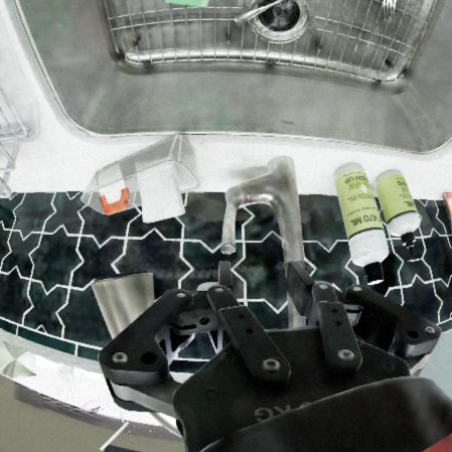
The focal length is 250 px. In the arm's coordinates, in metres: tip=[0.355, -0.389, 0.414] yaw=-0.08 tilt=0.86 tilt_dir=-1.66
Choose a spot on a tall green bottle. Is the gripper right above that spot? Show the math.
Tall green bottle: at (359, 214)
Going straight down, the gripper lands at: (236, 26)
Gap right in the image: about 0.193 m
Gap up in the image: about -0.129 m
Image right, in the arm's axes = (cos(yaw), sin(yaw)) = (cos(-0.08), sin(-0.08)) = (0.997, -0.080)
Image up, in the arm's axes = (-sin(yaw), cos(yaw)) = (0.080, 0.997)
Move = gap right * image right + gap up * image up = 0.193 * (0.997, -0.080) + (-0.129) * (0.080, 0.997) = (0.182, -0.144) m
Target = tip + move = (0.355, -0.389) + (0.182, -0.144) = (0.537, -0.533) m
Length of the move = sqrt(0.182^2 + (-0.144)^2) = 0.232 m
Lined up (within 0.02 m)? 0.232 >= 0.02, so no
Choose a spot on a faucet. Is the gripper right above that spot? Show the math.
Faucet: at (281, 172)
Going straight down, the gripper lands at: (236, 26)
Gap right in the image: about 0.071 m
Gap up in the image: about -0.129 m
Image right, in the arm's axes = (cos(yaw), sin(yaw)) = (cos(-0.08), sin(-0.08)) = (0.997, -0.080)
Image up, in the arm's axes = (-sin(yaw), cos(yaw)) = (0.080, 0.997)
Move = gap right * image right + gap up * image up = 0.071 * (0.997, -0.080) + (-0.129) * (0.080, 0.997) = (0.060, -0.134) m
Target = tip + move = (0.355, -0.389) + (0.060, -0.134) = (0.415, -0.523) m
Length of the move = sqrt(0.060^2 + (-0.134)^2) = 0.147 m
Lined up (within 0.02 m)? 0.147 >= 0.02, so no
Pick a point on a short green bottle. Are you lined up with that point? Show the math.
Short green bottle: at (388, 181)
Going straight down, the gripper lands at: (236, 26)
Gap right in the image: about 0.292 m
Gap up in the image: about -0.138 m
Image right, in the arm's axes = (cos(yaw), sin(yaw)) = (cos(-0.08), sin(-0.08)) = (0.997, -0.080)
Image up, in the arm's axes = (-sin(yaw), cos(yaw)) = (0.080, 0.997)
Move = gap right * image right + gap up * image up = 0.292 * (0.997, -0.080) + (-0.138) * (0.080, 0.997) = (0.280, -0.161) m
Target = tip + move = (0.355, -0.389) + (0.280, -0.161) = (0.635, -0.550) m
Length of the move = sqrt(0.280^2 + (-0.161)^2) = 0.323 m
Lined up (within 0.02 m)? 0.323 >= 0.02, so no
